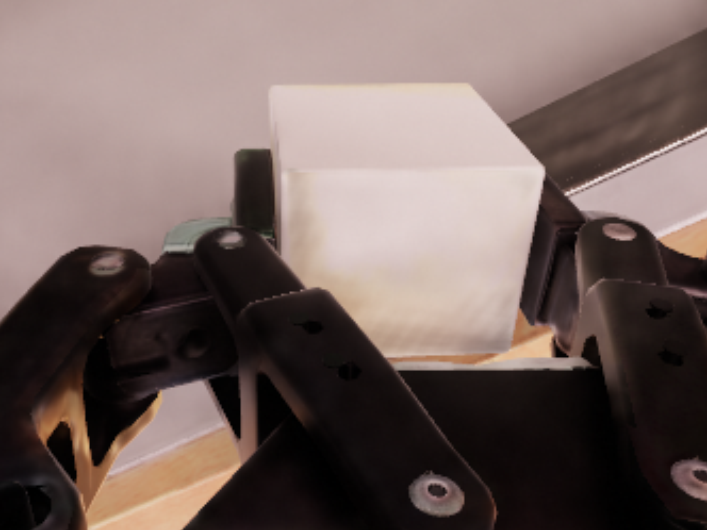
> What distance is the spot at x=567, y=282 from the camera at? (Unit: centimetres) Number only.
12.8
> the depth at the spot at x=563, y=428? (Unit: centimetres) Number only.
8.7
> Estimate the distance from the camera to the spot at x=211, y=220. (Unit: centimetres) Number only.
13.1
> Depth of the spot at x=235, y=520 from the viewer? (Unit: centimetres) Number only.
7.2
> The spot at x=335, y=405 is less than 17 centimeters from camera, true?
Yes.
> Distance from the spot at x=335, y=405 to the spot at x=563, y=428? (Unit: centimetres) Number only.
2.7
> Quick one: depth of the spot at x=220, y=405? (Unit: centimetres) Number only.
11.6
